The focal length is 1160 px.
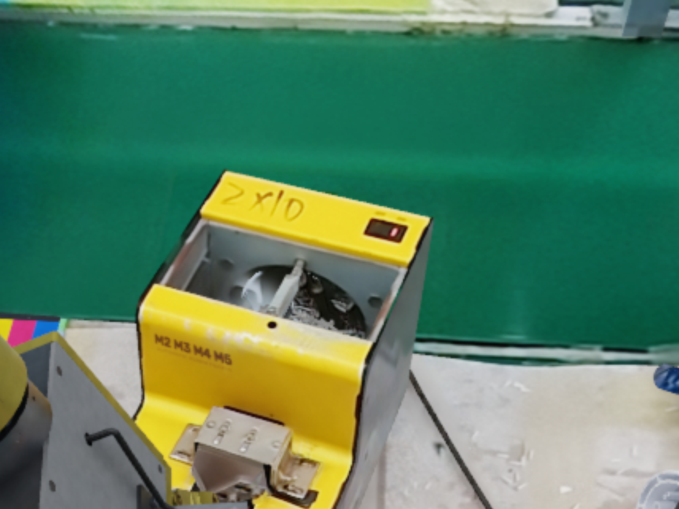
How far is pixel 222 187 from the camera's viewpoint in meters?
0.66

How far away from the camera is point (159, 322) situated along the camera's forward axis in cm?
58.6

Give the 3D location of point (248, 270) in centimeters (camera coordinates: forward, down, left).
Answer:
(66.0, 0.9, 5.2)

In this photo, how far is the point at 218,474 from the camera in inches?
22.78

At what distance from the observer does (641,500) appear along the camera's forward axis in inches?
26.54

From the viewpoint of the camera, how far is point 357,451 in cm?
60.3

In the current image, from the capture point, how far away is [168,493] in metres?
0.47

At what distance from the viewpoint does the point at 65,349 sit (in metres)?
0.43

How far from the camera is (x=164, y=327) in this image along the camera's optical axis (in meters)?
0.59

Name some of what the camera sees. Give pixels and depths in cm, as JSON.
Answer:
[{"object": "yellow machine", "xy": [308, 349], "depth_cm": 57.0}]
